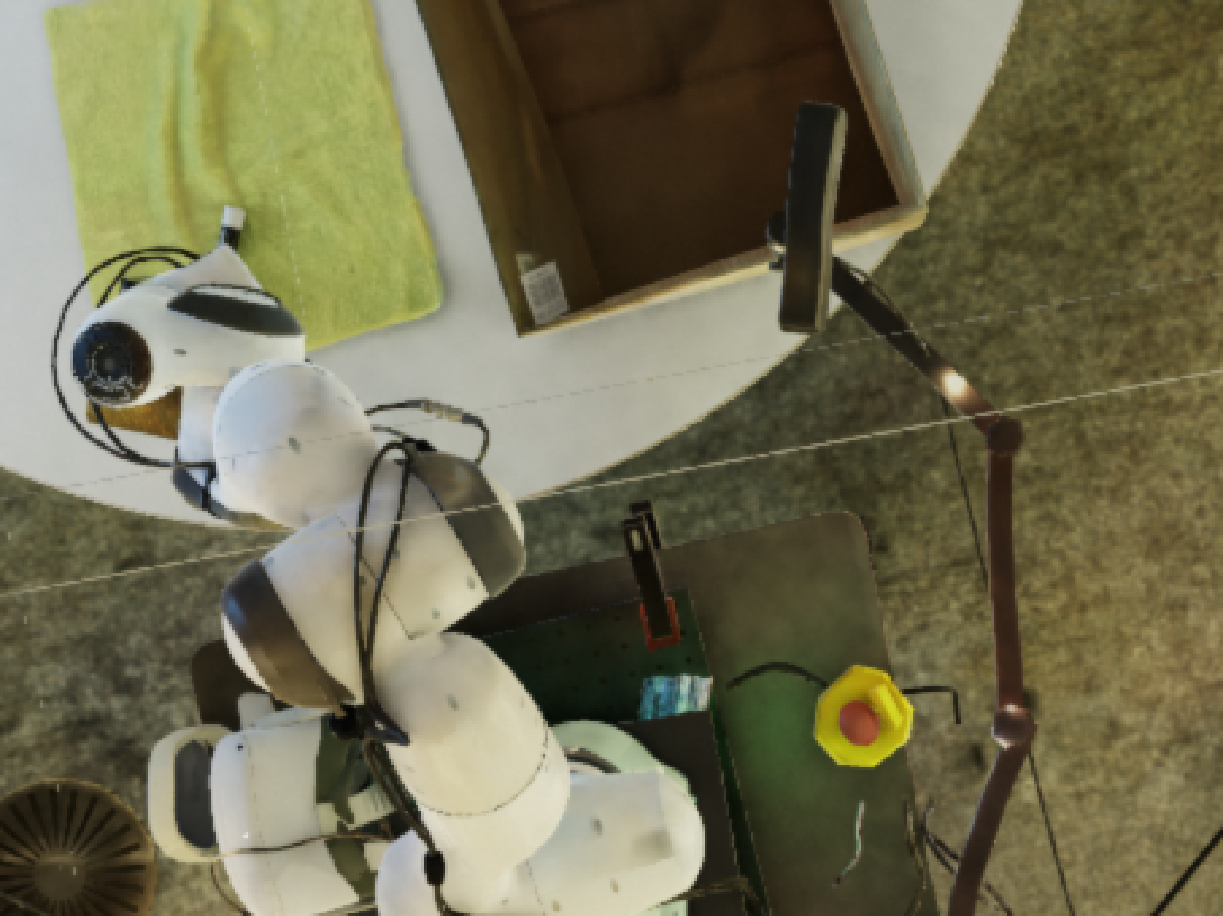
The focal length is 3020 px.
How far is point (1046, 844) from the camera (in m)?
3.482
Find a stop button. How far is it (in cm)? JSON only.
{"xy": [884, 717], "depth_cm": 261.6}
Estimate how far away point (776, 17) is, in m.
2.730
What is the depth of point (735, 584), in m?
2.705
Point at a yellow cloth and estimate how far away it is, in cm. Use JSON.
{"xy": [355, 217], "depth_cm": 274.0}
